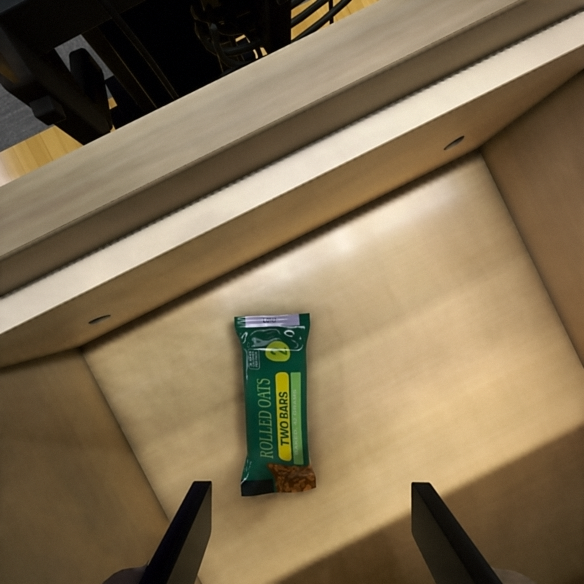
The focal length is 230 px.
- does the camera sit more than 23cm from the green snack bar at (288, 444)
- no
- Depth of the spot at pixel (292, 173) from the viewer?
- around 8.4cm
- Tell me the distance from the camera to the spot at pixel (551, 112).
- around 12.9cm
- Could you estimate how much farther the spot at pixel (20, 165) is from the camera than the spot at pixel (573, 93)?
- around 73.8cm
